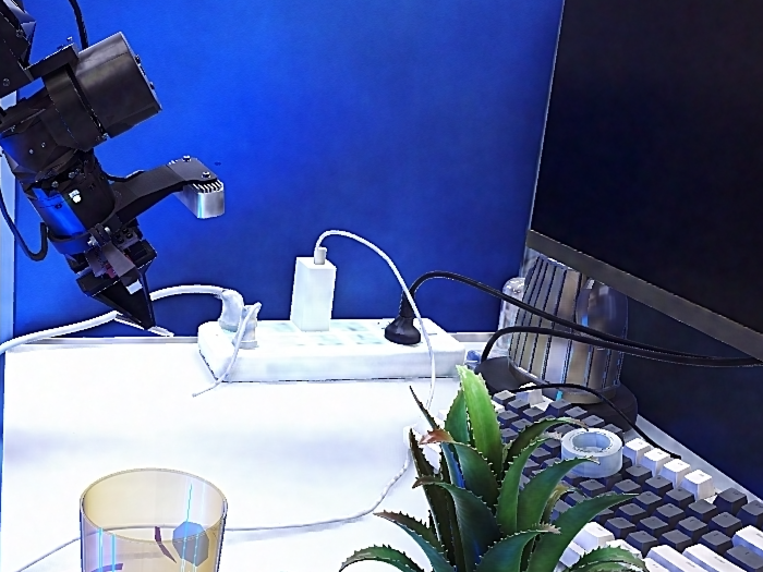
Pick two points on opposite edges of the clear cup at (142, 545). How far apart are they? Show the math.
Actual span ~ 7.5 cm
Edge pixels: (80, 545), (222, 545)
Apparent span = 222 - 80 = 142 px
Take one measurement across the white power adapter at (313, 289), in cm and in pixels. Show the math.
Actual span ~ 7.1 cm
Edge pixels: (308, 332), (316, 264)
Apparent span = sqrt((316 - 308)**2 + (332 - 264)**2) = 68 px
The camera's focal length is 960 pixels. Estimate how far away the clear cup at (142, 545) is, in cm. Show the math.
Distance = focal length * actual span / apparent span = 960 * 7.5 / 142 = 50.7 cm
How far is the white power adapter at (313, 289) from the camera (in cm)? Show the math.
Distance = focal length * actual span / apparent span = 960 * 7.1 / 68 = 100.2 cm
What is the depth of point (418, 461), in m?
0.327
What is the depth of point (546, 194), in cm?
81.4
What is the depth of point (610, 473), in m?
0.697
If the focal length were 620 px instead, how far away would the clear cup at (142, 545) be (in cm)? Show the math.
Distance = focal length * actual span / apparent span = 620 * 7.5 / 142 = 32.7 cm
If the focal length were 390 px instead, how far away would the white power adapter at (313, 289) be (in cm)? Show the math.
Distance = focal length * actual span / apparent span = 390 * 7.1 / 68 = 40.7 cm
